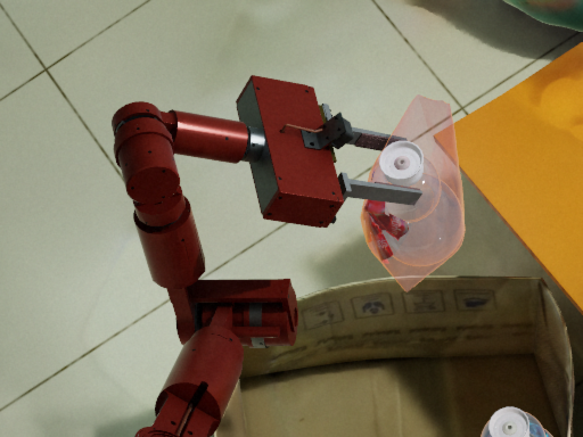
Which is further off, the spot at pixel (x=538, y=304) or the spot at pixel (x=147, y=172)?
=> spot at pixel (x=538, y=304)
the camera and the bagged bottle near (x=435, y=156) more than 1 m apart?
=> yes
Distance of the spot at pixel (x=149, y=198) from the lens (metres)? Digits only.
=> 2.2
At what distance from the camera does the spot at pixel (x=391, y=426) appear (metres)? Digits only.
=> 2.8
Find out if the spot at pixel (x=511, y=403) is farther than 2 m from the camera
=> yes
